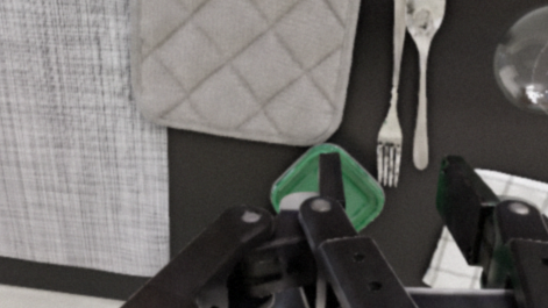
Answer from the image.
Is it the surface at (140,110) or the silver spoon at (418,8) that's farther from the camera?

surface at (140,110)

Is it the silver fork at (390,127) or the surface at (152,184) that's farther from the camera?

surface at (152,184)

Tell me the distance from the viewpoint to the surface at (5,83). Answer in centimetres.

49.5

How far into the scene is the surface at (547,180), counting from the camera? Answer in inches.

16.7

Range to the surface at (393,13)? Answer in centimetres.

40.0

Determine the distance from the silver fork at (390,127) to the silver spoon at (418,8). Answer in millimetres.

109

